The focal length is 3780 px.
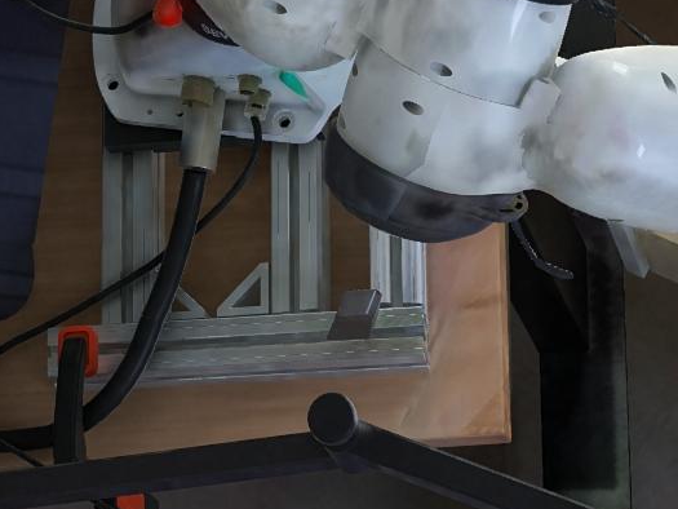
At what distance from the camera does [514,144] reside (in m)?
2.17

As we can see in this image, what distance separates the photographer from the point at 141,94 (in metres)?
2.74

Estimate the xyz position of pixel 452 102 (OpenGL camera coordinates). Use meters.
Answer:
(0.065, 0.086, -2.152)

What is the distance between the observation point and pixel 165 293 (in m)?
2.69

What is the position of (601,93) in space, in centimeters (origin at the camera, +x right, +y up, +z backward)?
(14.9, 9.1, -214.3)

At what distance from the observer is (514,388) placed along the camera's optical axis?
3512 millimetres

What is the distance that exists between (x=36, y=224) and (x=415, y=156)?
673 mm

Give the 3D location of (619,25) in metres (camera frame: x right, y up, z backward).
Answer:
(0.267, 0.219, -3.602)

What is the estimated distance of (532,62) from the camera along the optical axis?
215.9 centimetres

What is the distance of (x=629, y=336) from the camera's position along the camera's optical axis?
350.4 centimetres

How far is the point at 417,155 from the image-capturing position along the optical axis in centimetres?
216.7

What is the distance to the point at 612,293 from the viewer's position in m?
3.38

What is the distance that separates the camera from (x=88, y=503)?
11.708 feet
